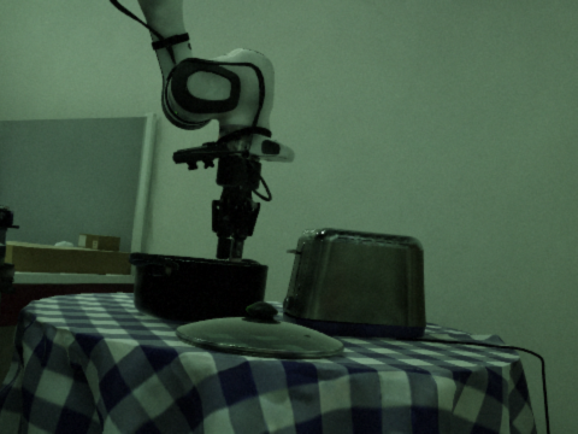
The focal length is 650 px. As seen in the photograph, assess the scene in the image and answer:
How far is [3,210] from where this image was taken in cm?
90.3

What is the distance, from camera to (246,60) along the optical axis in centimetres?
106.6

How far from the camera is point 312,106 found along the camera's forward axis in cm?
189.1

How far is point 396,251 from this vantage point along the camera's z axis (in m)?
1.151

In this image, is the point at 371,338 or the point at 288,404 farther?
the point at 371,338

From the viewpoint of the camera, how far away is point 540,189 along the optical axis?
4.998 feet

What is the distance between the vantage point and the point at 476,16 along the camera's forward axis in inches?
64.75

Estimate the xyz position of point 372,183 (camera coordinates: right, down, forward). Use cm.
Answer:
(22.5, -8.9, 176.1)

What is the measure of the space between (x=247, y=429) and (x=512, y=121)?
1097 mm

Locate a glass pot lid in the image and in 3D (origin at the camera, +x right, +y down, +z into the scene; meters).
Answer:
(275, 334), at (-0.019, 0.159, 0.877)

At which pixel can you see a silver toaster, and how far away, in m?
(332, 280), 1.122 m

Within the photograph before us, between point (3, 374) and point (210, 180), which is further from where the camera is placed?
point (3, 374)

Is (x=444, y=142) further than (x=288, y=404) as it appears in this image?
Yes

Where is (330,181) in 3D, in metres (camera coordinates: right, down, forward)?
(0.117, -0.100, 1.835)

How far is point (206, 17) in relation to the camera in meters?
2.157

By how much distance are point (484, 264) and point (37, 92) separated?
196.0cm

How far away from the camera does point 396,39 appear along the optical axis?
1.761 m

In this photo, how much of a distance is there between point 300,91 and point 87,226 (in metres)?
0.984

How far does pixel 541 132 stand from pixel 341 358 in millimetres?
909

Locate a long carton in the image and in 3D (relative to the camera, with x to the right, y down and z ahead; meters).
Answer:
(64, 262), at (-0.696, 0.140, 1.982)
